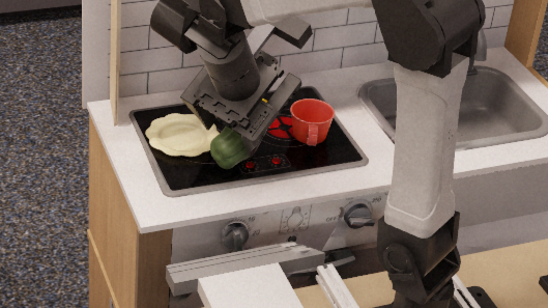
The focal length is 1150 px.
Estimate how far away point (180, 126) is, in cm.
153.6
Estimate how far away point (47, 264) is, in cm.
207.8
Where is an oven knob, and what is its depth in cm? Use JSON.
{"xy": [359, 220], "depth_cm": 146.1}
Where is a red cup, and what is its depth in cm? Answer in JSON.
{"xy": [310, 112], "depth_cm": 155.2}
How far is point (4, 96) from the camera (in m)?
2.522
